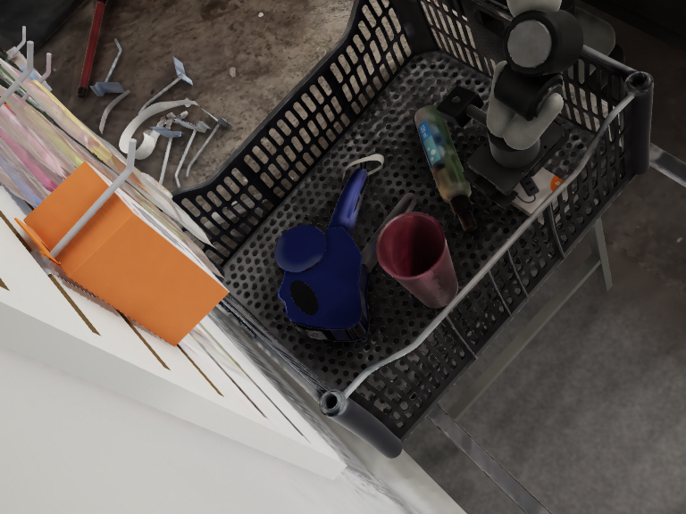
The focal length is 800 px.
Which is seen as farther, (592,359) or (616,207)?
(616,207)

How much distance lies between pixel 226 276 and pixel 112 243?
2.117ft

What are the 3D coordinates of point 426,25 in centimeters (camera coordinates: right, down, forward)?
(11.7, -32.4, 112.4)

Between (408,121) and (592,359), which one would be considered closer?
(408,121)

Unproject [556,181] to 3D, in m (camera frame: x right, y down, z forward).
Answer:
(0.269, -0.095, 1.012)

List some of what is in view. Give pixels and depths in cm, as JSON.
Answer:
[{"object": "clear plastic packaging", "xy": [69, 127], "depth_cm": 57.3}, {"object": "black plastic crate", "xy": [635, 153], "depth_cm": 95.3}, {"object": "metal wall hook", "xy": [159, 128], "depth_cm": 125.1}, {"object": "blue price label gun", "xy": [312, 269], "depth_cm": 104.5}]

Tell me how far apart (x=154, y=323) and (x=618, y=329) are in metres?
1.289

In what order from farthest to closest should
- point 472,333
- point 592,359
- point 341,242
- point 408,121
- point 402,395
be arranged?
point 592,359, point 408,121, point 341,242, point 472,333, point 402,395

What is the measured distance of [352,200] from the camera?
3.574 feet

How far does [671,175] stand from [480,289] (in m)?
0.328

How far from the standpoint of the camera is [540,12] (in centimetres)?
77.9

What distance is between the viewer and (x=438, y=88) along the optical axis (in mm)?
1149

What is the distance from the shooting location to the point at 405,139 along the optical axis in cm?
113.4

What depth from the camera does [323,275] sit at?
1.036 meters

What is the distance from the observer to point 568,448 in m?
1.598

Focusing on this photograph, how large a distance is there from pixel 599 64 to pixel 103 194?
1.947ft

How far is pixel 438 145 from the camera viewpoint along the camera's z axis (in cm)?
107.1

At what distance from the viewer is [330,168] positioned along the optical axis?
3.810ft
